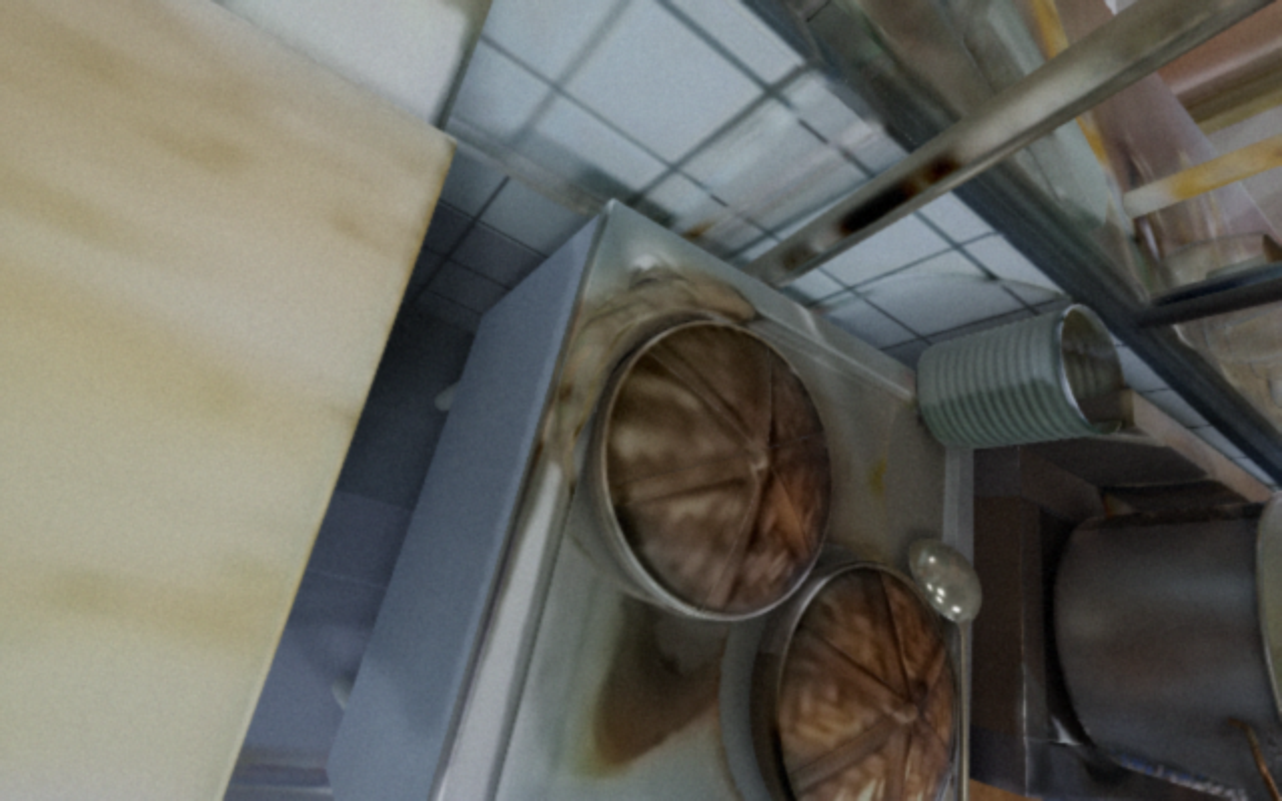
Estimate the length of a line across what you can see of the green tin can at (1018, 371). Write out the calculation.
Real size ≈ 14.7 cm
Endpoints: (1013, 322), (1026, 442)
Apparent size = √((1026 − 1013)² + (442 − 322)²) = 121 px
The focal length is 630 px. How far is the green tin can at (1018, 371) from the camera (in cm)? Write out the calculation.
Distance from the camera = focal length × real size / apparent size = 630 × 14.7 / 121 = 76.5 cm
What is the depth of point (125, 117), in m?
0.351
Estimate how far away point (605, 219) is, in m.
0.615
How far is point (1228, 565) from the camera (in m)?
0.662
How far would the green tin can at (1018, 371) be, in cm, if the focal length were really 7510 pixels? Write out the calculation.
Distance from the camera = focal length × real size / apparent size = 7510 × 14.7 / 121 = 912.4 cm
